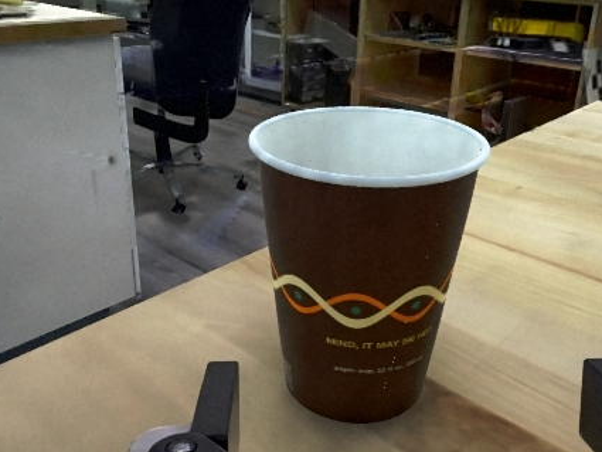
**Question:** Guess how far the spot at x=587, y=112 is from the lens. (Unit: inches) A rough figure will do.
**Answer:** 28 inches

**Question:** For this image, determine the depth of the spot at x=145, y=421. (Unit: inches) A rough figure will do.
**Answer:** 10 inches

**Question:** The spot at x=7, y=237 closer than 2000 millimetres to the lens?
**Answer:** Yes

